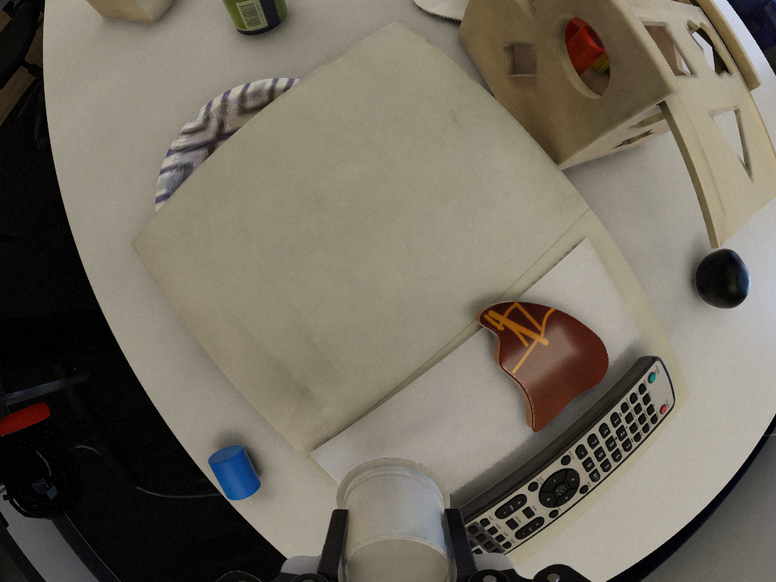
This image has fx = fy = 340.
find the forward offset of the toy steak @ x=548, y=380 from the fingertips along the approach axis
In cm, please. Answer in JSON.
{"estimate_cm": 5.9}

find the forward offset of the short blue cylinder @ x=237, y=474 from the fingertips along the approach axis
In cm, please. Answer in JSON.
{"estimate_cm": 8.4}

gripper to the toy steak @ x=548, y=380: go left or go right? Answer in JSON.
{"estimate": "right"}

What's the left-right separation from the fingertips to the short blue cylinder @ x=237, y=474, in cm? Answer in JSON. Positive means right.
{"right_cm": -10.9}

